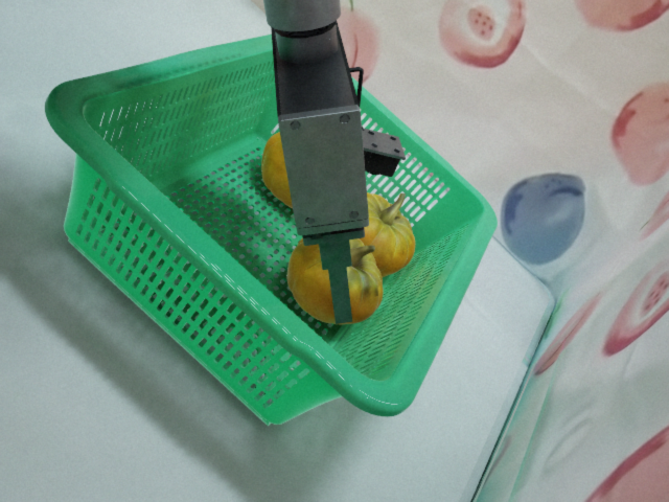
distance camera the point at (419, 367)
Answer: 39.8 centimeters.
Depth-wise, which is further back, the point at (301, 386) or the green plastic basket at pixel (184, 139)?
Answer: The green plastic basket at pixel (184, 139).
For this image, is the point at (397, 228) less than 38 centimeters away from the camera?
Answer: No.
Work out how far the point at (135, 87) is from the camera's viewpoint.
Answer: 41.8 centimeters.
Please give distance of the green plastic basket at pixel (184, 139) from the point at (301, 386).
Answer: 23.1 centimeters.
